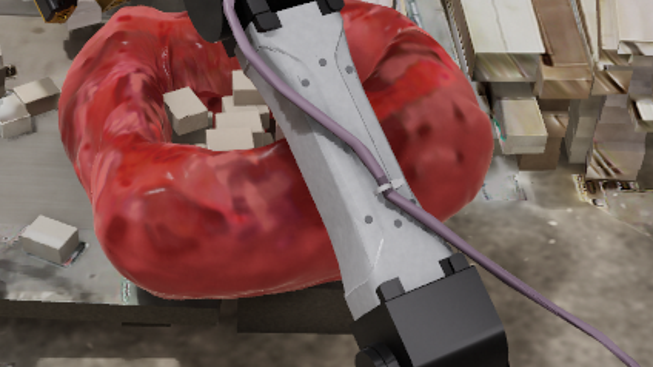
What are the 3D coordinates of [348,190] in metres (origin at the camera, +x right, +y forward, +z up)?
(0.014, 0.714, -0.004)

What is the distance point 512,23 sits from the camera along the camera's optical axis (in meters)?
1.04

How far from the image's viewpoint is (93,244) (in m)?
0.94

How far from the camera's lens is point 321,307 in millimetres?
931

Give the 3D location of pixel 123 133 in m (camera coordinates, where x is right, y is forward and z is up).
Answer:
(-0.152, 0.881, 0.038)

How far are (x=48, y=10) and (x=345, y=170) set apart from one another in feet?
1.52

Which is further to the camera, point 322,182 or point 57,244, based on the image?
point 57,244

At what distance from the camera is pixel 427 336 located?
27.19 inches

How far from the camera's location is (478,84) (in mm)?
1077

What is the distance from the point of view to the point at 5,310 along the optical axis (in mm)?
899

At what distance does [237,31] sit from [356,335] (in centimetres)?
20.3

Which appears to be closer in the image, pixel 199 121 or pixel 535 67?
pixel 199 121

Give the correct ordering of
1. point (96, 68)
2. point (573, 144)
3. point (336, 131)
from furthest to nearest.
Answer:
point (573, 144) → point (96, 68) → point (336, 131)

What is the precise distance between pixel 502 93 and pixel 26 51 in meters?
0.46

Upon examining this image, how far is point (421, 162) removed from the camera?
86.3 cm

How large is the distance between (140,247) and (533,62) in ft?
1.29

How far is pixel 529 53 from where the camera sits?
101.1cm
